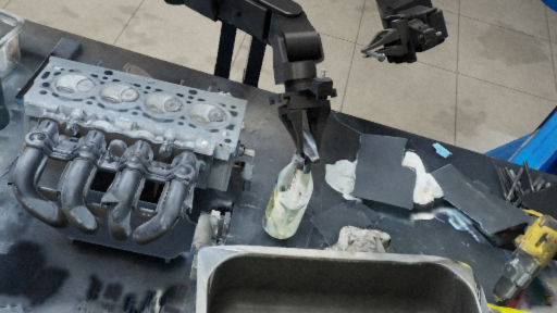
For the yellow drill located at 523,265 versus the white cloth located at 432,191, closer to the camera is the yellow drill.
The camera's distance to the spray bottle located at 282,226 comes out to 1166 millimeters.
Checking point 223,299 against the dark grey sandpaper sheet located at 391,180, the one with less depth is point 223,299.
